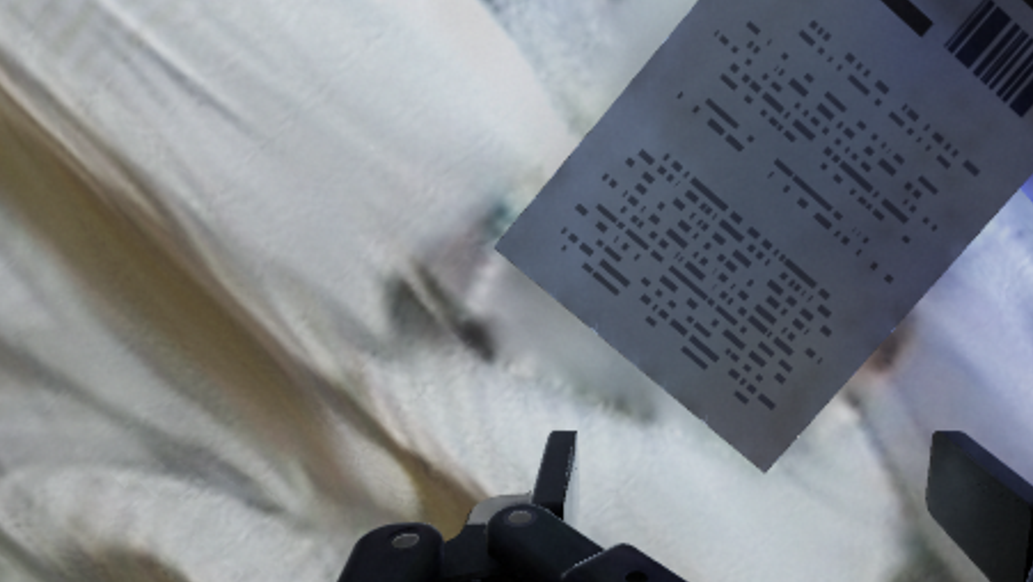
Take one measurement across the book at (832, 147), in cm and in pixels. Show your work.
Actual size ≈ 12.7 cm
Edge pixels: (680, 20), (960, 254)
Size in the image = √((960 - 680)² + (254 - 20)²) = 365 px
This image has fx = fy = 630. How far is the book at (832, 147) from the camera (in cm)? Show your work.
Depth = focal length × actual size / size in the image = 630 × 12.7 / 365 = 21.9 cm
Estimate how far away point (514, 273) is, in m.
0.23
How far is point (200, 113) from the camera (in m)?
0.22
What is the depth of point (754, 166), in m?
0.22
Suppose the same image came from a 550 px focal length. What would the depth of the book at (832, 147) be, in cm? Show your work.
Depth = focal length × actual size / size in the image = 550 × 12.7 / 365 = 19.1 cm
